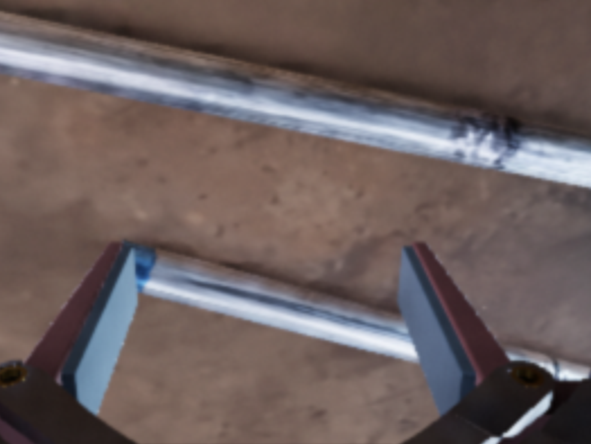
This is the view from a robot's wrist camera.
Between the spot at (409, 1) and the spot at (289, 363), which is further from where the shot was taken?
Answer: spot at (289, 363)
Out of the spot at (75, 39) and the spot at (574, 143), which is closer in?
Answer: spot at (75, 39)
Order the spot at (434, 280) and the spot at (461, 64) by distance to the camera: which is closest?
Answer: spot at (434, 280)
